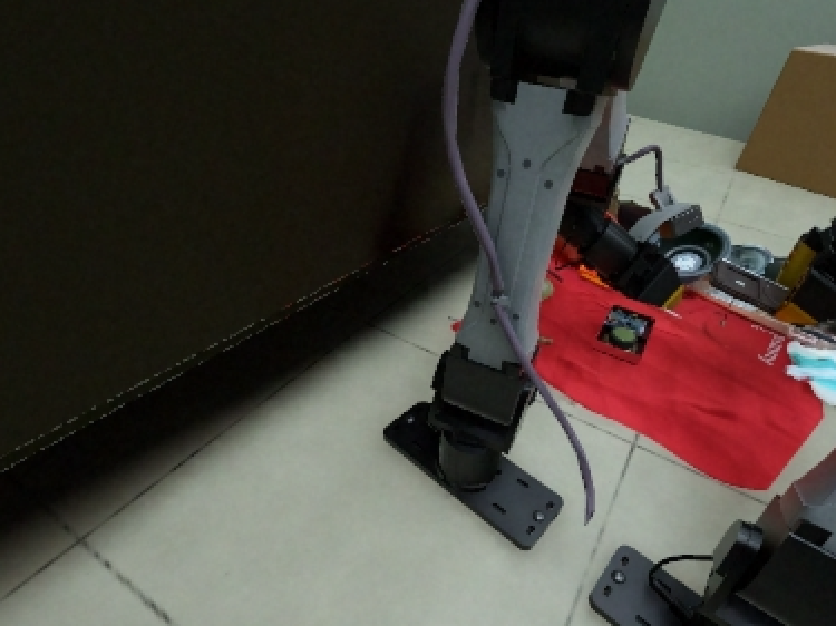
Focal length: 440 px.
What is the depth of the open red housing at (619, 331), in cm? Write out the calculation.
True size ~ 7.0 cm
Edges: (602, 325), (647, 343)
Size in the image = sqrt((647 - 602)**2 + (343 - 325)**2) = 48 px
Depth = focal length * true size / size in the image = 440 * 7.0 / 48 = 64.2 cm
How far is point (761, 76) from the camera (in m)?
1.453
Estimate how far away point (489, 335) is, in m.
0.345
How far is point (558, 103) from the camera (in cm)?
24.9
